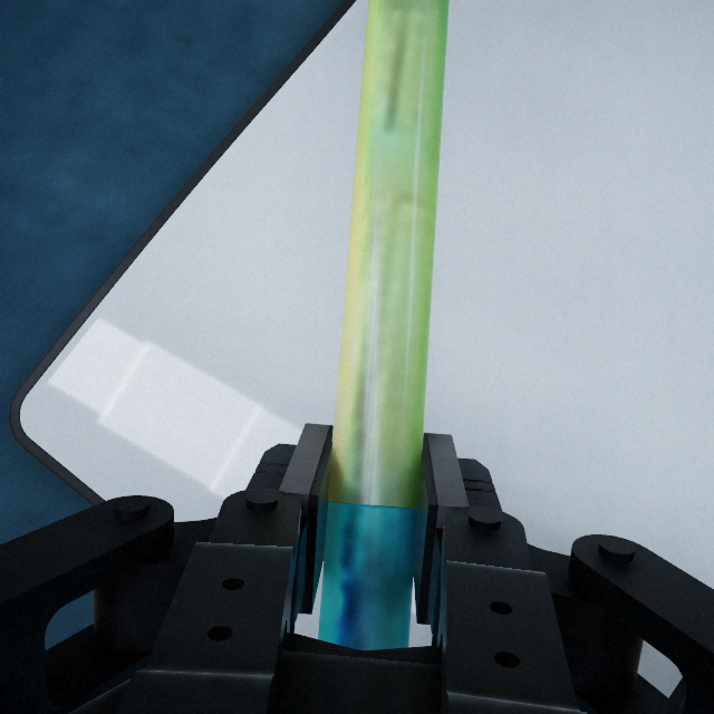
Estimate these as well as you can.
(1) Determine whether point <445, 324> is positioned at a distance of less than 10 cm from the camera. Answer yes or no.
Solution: no
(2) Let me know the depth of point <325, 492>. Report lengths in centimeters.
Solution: 13.4
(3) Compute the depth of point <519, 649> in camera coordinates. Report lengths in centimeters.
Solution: 7.6
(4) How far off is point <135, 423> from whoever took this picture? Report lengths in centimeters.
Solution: 24.4
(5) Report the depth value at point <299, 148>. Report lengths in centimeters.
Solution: 26.0
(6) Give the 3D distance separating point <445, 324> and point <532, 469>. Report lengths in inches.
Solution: 2.1
